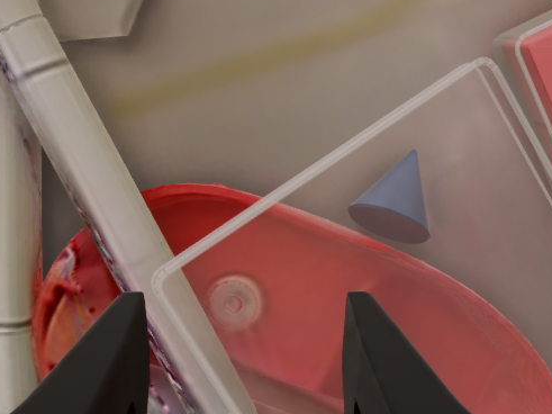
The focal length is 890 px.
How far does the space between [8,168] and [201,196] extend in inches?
1.70

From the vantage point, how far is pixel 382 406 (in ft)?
0.30

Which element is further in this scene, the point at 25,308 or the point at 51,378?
the point at 25,308

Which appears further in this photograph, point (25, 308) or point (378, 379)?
point (25, 308)

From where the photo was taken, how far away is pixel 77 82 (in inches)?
7.29

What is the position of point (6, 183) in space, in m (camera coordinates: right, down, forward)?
(-0.060, -0.005, 0.195)

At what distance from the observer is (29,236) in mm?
200

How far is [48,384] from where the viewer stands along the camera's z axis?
0.300 feet

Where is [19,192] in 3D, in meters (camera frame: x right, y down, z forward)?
(-0.057, -0.003, 0.197)

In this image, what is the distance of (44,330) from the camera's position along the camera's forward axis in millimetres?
203

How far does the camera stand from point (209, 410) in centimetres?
19.0

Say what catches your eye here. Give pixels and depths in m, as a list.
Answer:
- white marker (73, 160): 0.182 m

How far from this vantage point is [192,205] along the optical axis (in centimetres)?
20.4

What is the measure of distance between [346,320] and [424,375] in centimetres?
2.7

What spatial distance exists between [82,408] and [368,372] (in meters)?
0.03

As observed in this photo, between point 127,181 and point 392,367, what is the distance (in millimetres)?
104

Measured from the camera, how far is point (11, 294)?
0.20 metres
